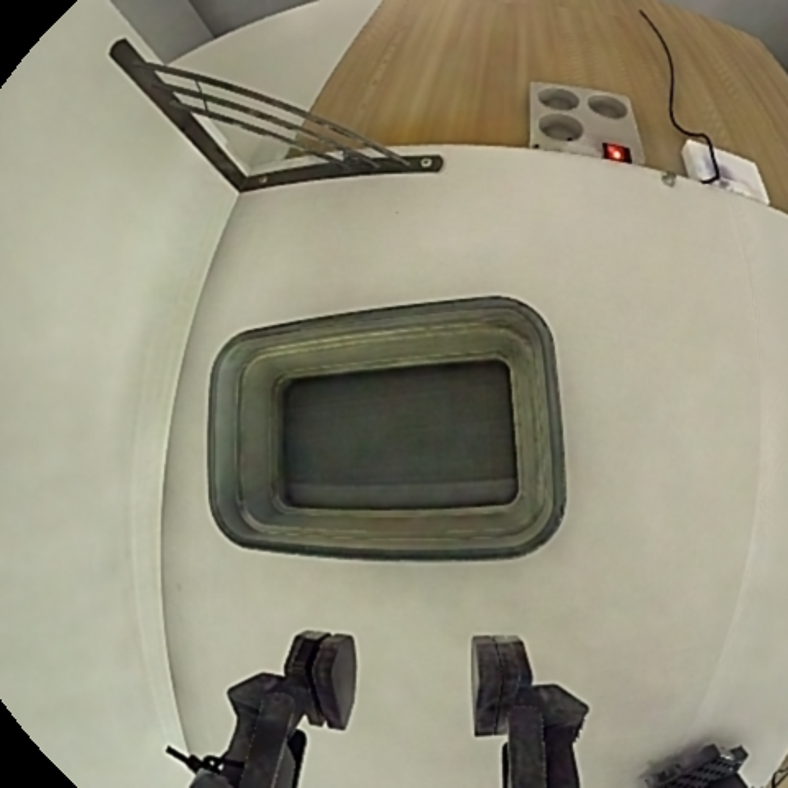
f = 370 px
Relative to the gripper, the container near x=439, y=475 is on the right.
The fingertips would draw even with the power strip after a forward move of 12.6 cm.
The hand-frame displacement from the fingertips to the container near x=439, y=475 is 1.0 cm right, 5.1 cm up and 8.6 cm forward.
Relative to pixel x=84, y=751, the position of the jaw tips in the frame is higher.
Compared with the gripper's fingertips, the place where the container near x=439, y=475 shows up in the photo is higher.
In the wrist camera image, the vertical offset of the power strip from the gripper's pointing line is 30.2 cm up.
